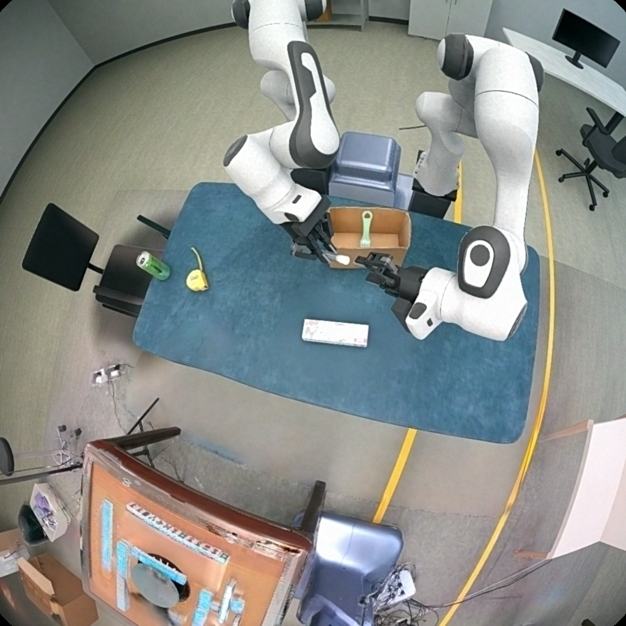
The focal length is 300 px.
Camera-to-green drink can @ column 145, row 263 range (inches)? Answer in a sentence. From where the picture was taken, the green drink can @ column 145, row 263 is about 35.2 inches away.
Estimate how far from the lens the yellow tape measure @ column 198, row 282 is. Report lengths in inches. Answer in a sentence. The distance from the camera to the yellow tape measure @ column 198, row 282 comes out to 38.2 inches.
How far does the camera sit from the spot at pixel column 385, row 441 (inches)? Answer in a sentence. The spot at pixel column 385, row 441 is at a depth of 58.8 inches.
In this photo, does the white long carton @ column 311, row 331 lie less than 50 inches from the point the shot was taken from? Yes
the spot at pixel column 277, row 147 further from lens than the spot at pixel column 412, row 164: No
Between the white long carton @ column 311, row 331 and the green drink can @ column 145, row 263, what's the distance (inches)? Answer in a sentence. The distance from the white long carton @ column 311, row 331 to the green drink can @ column 145, row 263 is 23.7 inches.
